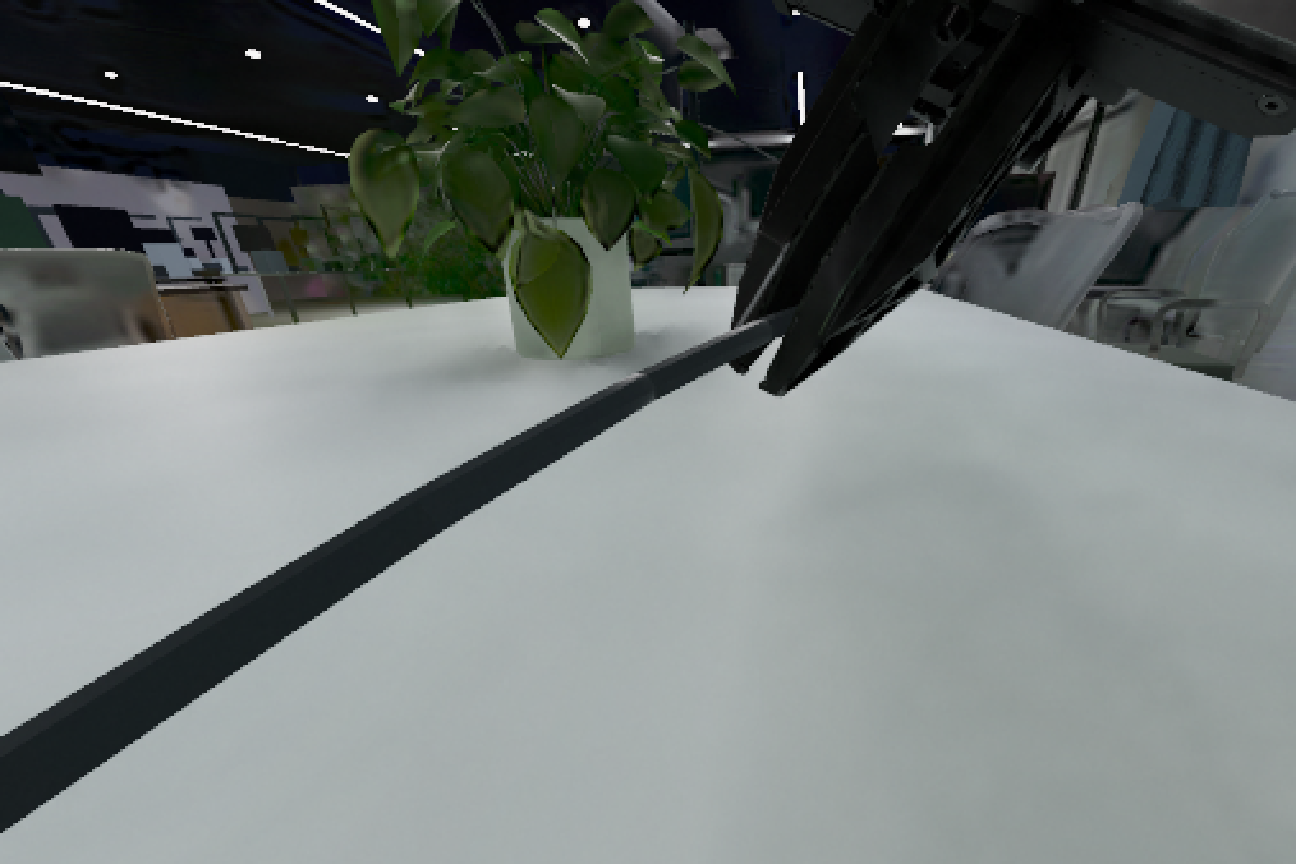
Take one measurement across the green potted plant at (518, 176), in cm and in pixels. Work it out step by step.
Physical size ~ 29.6 cm
Endpoints: (350, 169), (712, 186)
Size in pixels = sqrt((712 - 350)**2 + (186 - 169)**2) = 362 px
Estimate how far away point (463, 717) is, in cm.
11.0
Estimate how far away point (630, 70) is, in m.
0.473
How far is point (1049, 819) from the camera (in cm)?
8.7
